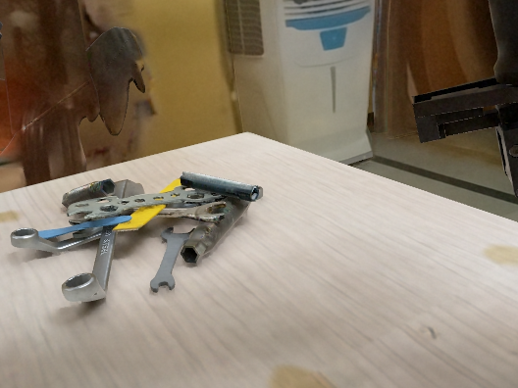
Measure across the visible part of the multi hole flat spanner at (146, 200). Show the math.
Physical size ≈ 12.6 cm
Edge pixels: (66, 211), (208, 192)
Apparent size = √((208 − 66)² + (211 − 192)²) = 143 px
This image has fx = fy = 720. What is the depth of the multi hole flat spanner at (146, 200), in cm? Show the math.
Distance from the camera = focal length × physical size ÷ apparent size = 720 × 12.6 ÷ 143 = 63.4 cm
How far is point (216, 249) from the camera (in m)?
0.590
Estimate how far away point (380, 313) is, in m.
0.469
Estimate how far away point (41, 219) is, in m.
0.695
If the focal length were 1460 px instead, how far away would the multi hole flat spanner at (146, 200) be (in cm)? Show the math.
Distance from the camera = focal length × physical size ÷ apparent size = 1460 × 12.6 ÷ 143 = 128.6 cm
